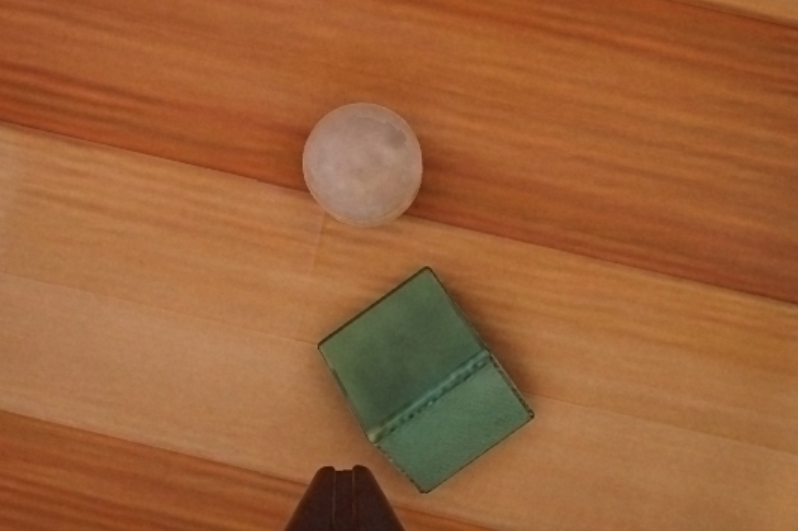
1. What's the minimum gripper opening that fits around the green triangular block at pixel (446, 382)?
3 centimeters
